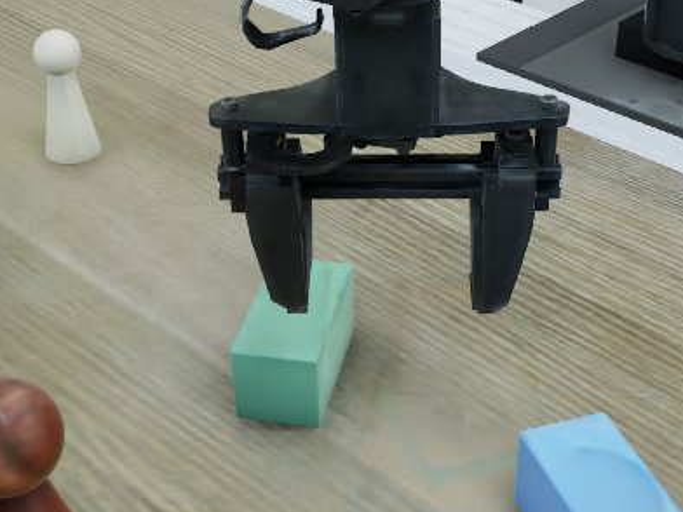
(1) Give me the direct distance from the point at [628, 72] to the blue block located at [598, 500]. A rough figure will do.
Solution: approx. 0.34 m
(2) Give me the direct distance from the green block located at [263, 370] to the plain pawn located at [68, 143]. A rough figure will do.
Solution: approx. 0.21 m
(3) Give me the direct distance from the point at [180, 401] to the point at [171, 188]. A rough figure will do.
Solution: approx. 0.14 m
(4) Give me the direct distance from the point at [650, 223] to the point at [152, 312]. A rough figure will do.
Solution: approx. 0.21 m
